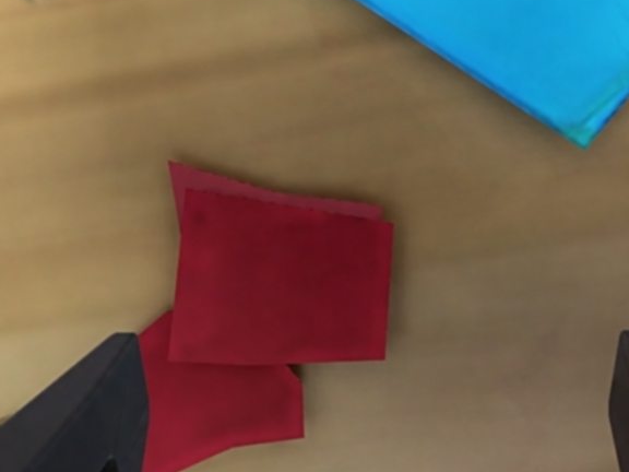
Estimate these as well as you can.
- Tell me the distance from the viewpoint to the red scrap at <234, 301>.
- 17cm.
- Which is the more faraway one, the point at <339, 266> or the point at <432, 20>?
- The point at <339, 266>.
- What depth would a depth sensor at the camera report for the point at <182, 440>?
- 18cm.
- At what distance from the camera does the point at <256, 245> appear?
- 16cm.
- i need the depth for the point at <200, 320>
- 17cm.
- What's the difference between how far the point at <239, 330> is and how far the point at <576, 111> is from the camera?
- 2cm.
